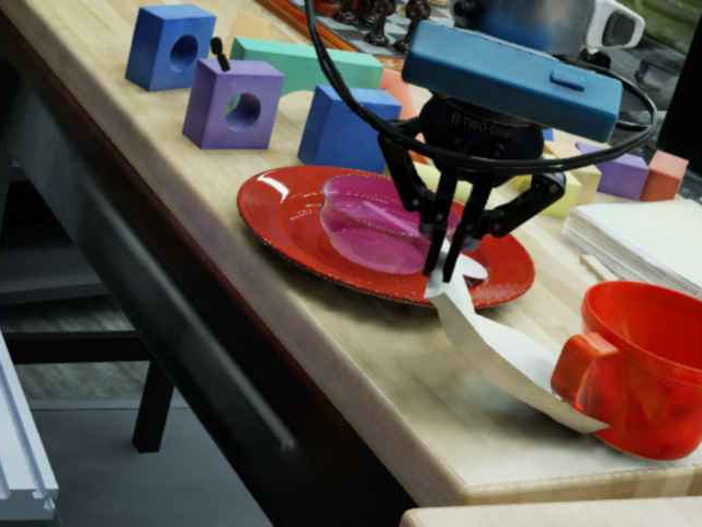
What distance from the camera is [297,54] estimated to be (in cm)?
150.2

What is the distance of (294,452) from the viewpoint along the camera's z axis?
119.6 centimetres

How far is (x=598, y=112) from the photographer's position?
0.891 m

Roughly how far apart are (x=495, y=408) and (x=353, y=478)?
0.116m

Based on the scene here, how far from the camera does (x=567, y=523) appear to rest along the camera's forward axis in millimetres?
984

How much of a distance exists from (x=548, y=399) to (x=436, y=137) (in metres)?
0.197

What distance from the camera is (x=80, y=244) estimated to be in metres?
1.583

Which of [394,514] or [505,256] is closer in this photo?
[394,514]

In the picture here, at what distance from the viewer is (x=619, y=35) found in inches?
39.07

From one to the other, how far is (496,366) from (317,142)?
443 mm

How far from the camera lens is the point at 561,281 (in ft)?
4.424

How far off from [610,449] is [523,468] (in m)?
0.088

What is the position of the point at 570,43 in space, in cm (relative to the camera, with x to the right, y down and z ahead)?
(13.6, -13.6, 95.2)

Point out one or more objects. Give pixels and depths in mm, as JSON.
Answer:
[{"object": "blue block", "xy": [173, 62], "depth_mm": 1552}, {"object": "red container", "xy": [626, 368], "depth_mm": 1047}, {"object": "red block", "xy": [667, 180], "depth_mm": 1590}, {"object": "white napkin", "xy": [516, 358], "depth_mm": 1137}, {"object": "purple block", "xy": [236, 133], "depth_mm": 1428}]

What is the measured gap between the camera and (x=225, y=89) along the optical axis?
1.397 m

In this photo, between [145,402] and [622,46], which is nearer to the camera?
[622,46]

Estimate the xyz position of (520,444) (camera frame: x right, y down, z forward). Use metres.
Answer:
(0.117, 0.125, 1.063)

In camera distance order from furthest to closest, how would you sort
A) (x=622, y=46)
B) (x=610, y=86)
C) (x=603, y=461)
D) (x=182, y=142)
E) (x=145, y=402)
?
(x=145, y=402) → (x=182, y=142) → (x=603, y=461) → (x=622, y=46) → (x=610, y=86)
